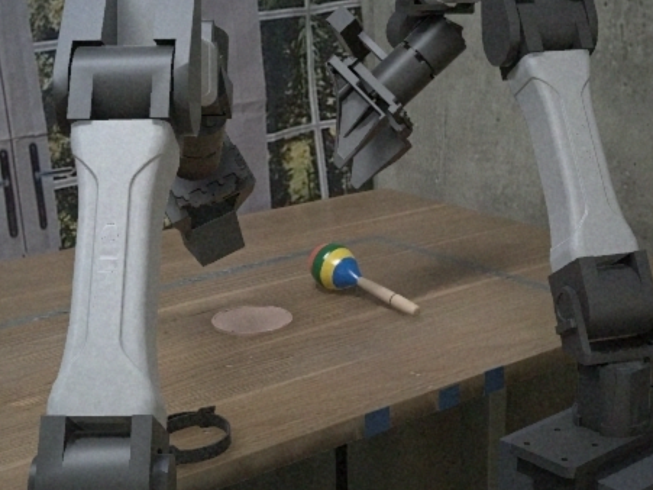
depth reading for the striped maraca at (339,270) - 137cm
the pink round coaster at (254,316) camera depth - 130cm
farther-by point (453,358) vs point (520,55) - 17cm
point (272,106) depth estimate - 181cm
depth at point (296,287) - 142cm
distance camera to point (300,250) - 159cm
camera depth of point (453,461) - 197cm
